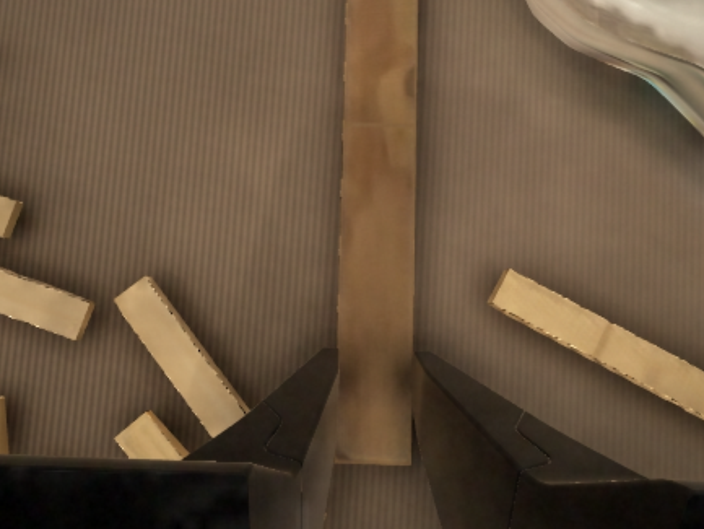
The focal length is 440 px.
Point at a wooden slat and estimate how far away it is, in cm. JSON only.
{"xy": [387, 293], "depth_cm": 10.9}
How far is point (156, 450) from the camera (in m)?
0.10
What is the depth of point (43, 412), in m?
0.11
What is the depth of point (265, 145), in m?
0.12
